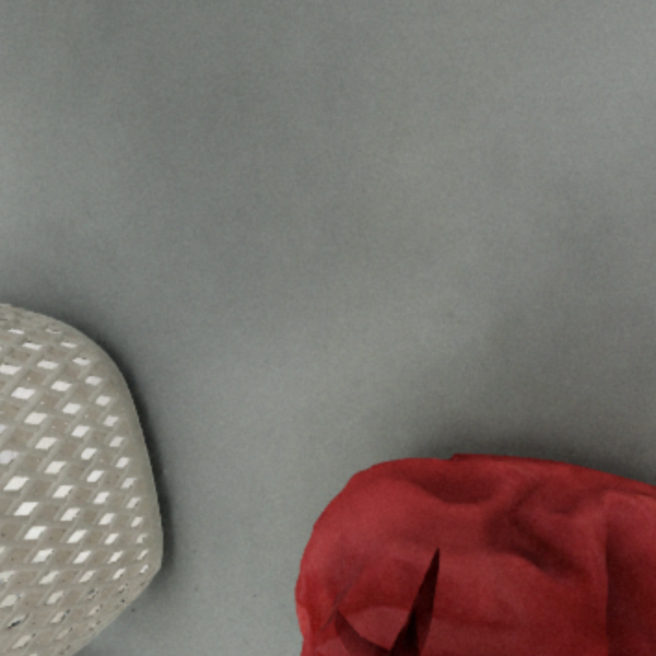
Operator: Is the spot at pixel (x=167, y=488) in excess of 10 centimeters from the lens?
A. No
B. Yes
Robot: B
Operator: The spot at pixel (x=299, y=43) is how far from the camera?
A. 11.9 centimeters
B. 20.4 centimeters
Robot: B
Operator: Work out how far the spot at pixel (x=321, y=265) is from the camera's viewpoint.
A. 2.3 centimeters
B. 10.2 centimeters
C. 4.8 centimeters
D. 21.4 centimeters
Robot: D
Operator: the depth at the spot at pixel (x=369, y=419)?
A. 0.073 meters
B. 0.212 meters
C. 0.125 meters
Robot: B
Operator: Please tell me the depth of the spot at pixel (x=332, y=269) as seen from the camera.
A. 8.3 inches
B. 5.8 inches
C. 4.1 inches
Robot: A
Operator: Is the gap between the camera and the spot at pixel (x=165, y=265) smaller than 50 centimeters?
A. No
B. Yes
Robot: B
